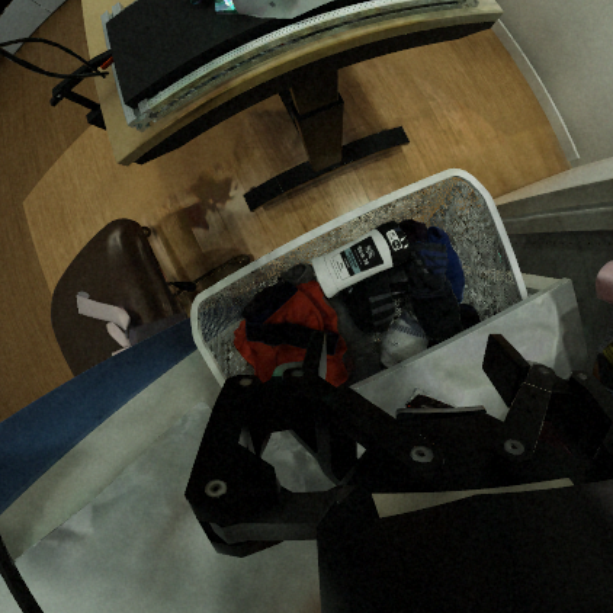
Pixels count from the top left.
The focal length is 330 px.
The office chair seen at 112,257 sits 32 in from the camera.
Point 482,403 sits 14 in from the camera.
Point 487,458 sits 3 in from the camera.
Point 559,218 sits 18 in from the camera.
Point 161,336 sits 17 in from the camera.
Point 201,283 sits 50 in from the camera.
